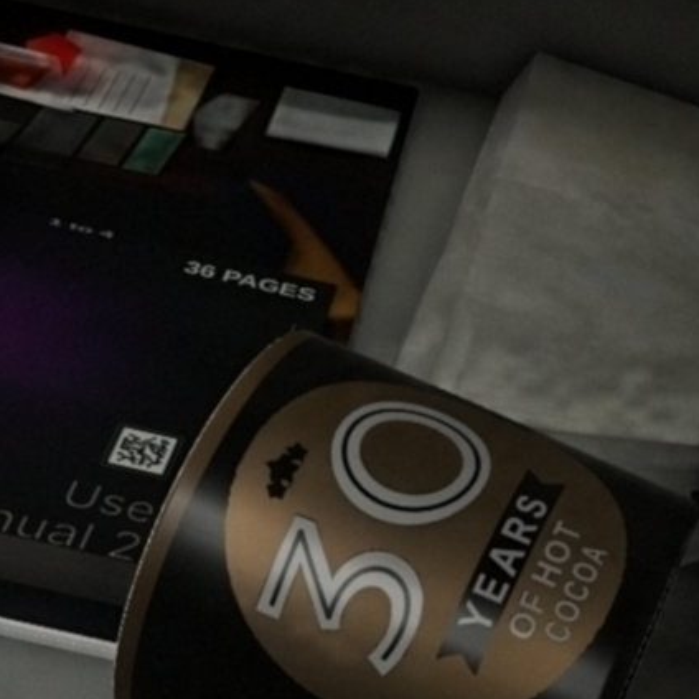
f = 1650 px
Give me the range from the camera to the point at x=594, y=98. -> 56.8 centimeters.
closer to camera: the point at x=107, y=698 or the point at x=109, y=93? -> The point at x=107, y=698.
Let me know the depth of the point at x=154, y=107. -> 55.6 centimeters.
